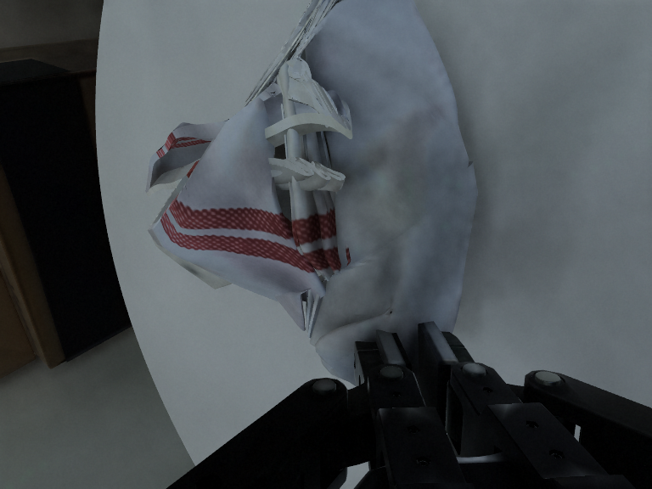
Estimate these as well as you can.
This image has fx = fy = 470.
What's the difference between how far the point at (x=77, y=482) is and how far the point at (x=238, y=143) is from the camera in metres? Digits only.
0.637
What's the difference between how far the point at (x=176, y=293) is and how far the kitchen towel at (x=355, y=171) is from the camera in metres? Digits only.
0.276
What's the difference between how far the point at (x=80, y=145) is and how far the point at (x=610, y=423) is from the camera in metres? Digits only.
0.732
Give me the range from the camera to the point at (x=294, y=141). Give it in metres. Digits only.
0.147
